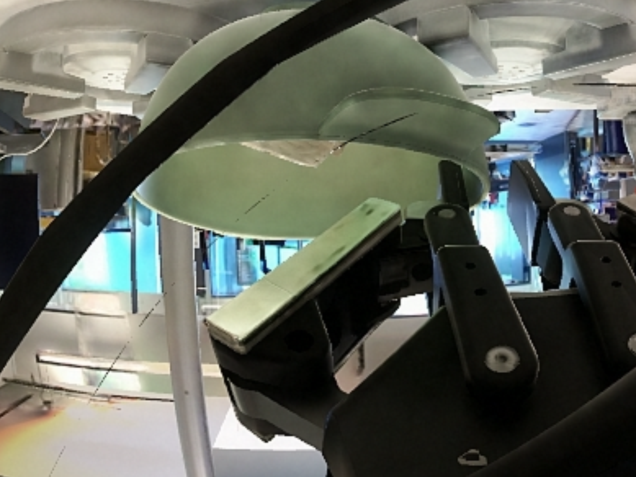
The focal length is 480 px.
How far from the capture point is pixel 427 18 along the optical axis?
0.435ft

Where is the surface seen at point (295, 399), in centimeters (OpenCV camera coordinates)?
(-0.5, 3.0, 8.7)

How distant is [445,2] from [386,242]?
79 millimetres

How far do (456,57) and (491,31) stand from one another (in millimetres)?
24

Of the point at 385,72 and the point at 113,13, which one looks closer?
the point at 385,72

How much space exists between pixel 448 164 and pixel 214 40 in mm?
85

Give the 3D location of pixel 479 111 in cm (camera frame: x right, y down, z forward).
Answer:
(3.3, -2.6, 9.2)

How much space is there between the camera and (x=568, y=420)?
0.61 inches

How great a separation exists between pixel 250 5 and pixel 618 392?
170 mm

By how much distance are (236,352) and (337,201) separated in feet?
0.445

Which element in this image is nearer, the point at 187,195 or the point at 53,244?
the point at 53,244

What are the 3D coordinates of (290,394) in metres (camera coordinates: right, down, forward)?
(-0.006, 0.030, 0.088)

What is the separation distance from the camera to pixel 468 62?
0.494 ft

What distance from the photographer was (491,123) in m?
0.097

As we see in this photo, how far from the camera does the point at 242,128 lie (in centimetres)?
10.3

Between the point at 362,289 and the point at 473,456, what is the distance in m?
0.056

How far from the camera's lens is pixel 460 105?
90 mm

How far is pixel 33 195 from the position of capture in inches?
60.85

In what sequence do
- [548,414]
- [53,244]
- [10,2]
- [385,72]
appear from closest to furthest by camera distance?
[53,244] < [548,414] < [385,72] < [10,2]

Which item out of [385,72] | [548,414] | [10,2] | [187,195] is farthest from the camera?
[187,195]

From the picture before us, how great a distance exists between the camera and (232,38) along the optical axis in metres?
0.115

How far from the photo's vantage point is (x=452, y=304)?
0.285 ft

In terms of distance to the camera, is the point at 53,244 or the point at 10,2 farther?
the point at 10,2
